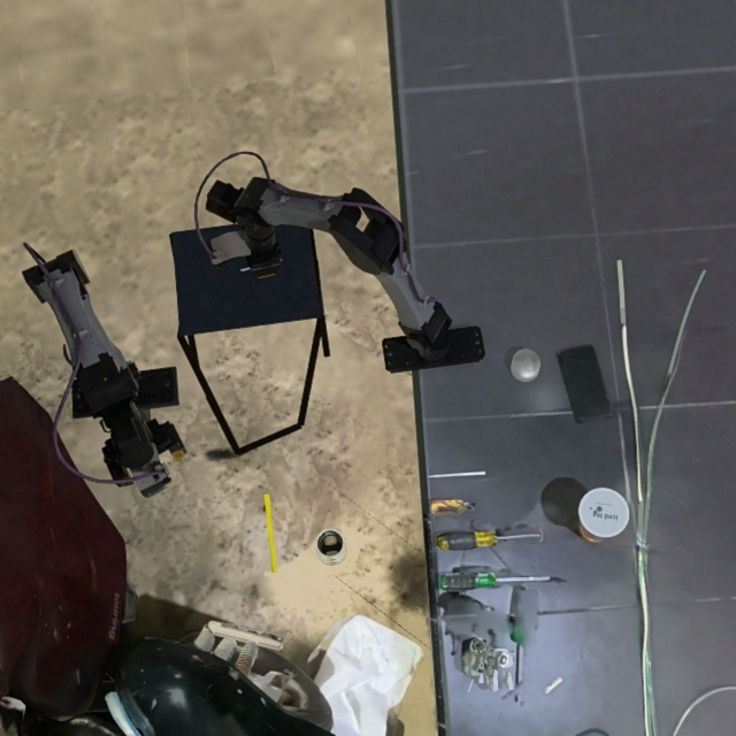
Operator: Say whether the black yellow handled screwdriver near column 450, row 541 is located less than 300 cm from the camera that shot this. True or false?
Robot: true
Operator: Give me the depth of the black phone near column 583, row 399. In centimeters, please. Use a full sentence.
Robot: The estimated depth of the black phone near column 583, row 399 from the camera is 226 cm.
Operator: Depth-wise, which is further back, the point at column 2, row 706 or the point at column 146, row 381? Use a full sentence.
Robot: Of the two, the point at column 2, row 706 and the point at column 146, row 381, the farther is the point at column 146, row 381.
